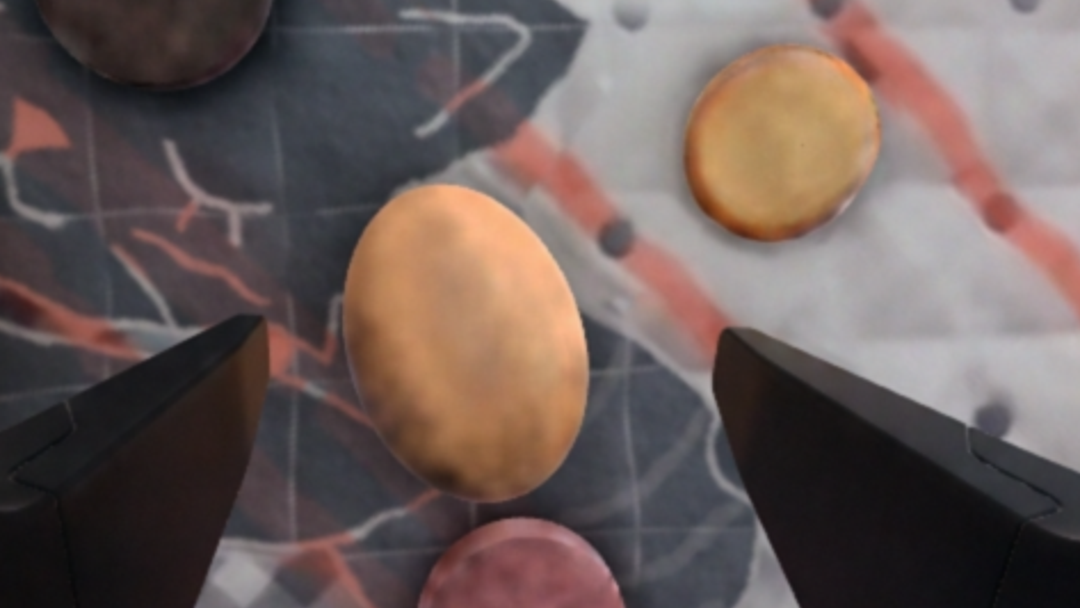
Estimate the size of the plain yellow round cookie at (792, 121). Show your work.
Real size ≈ 4.3 cm
Edges: (722, 228), (836, 57)
Size in the image = √((836 − 722)² + (228 − 57)²) = 206 px
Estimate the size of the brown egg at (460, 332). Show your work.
Real size ≈ 5.6 cm
Edges: (413, 190), (515, 498)
Size in the image = √((515 − 413)² + (498 − 190)²) = 324 px
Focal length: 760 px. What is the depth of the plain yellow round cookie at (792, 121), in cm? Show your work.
Depth = focal length × real size ÷ size in the image = 760 × 4.3 ÷ 206 = 15.9 cm
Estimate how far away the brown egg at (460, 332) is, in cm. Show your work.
Depth = focal length × real size ÷ size in the image = 760 × 5.6 ÷ 324 = 13.1 cm
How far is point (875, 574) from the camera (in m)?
0.075
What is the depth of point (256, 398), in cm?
10.4
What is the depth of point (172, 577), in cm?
8.0
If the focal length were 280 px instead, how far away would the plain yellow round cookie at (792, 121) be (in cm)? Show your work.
Depth = focal length × real size ÷ size in the image = 280 × 4.3 ÷ 206 = 5.8 cm
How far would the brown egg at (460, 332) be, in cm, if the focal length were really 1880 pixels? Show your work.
Depth = focal length × real size ÷ size in the image = 1880 × 5.6 ÷ 324 = 32.5 cm
